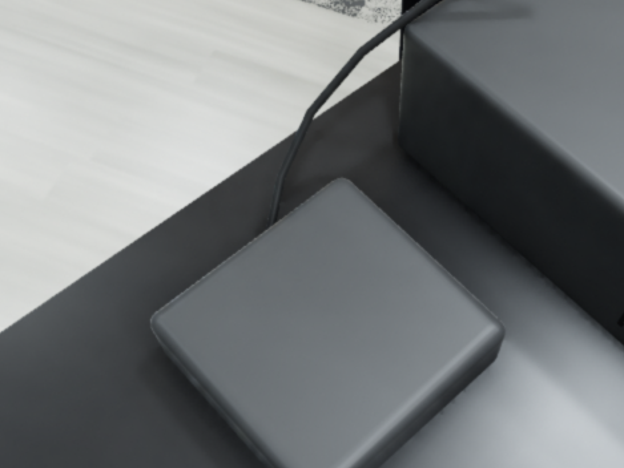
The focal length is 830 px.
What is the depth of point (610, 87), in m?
0.354
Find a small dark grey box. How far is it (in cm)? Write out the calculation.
Position in the image: (305, 334)
Opposite edges: (229, 425), (421, 248)
Size in the image = sqrt((421 - 229)^2 + (425 - 248)^2) = 261 px
Physical size: about 11.4 cm
Depth = focal length * physical size / size in the image = 830 * 11.4 / 261 = 36.3 cm
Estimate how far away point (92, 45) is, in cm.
154.6
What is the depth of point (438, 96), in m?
0.379
